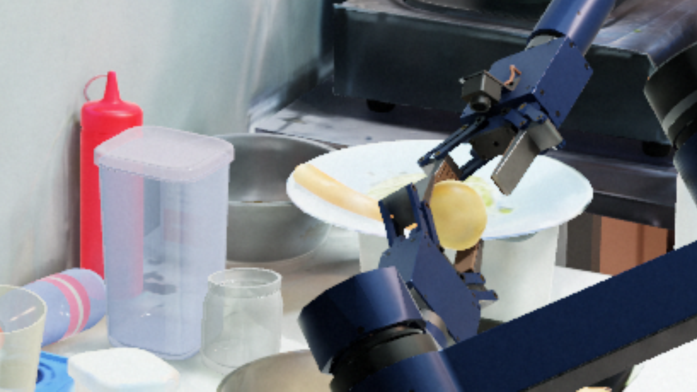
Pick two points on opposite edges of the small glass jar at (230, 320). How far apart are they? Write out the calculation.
Physical span: about 7.1 cm
Edges: (201, 319), (282, 323)
Apparent span = sqrt((282 - 201)^2 + (323 - 319)^2) = 81 px
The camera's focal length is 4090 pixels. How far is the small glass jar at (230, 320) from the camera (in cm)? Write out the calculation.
Depth = focal length * physical span / apparent span = 4090 * 7.1 / 81 = 358.5 cm
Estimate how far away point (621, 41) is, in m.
3.989
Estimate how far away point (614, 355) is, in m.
2.616
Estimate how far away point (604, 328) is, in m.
2.615
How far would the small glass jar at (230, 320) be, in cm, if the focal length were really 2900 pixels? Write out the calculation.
Depth = focal length * physical span / apparent span = 2900 * 7.1 / 81 = 254.2 cm
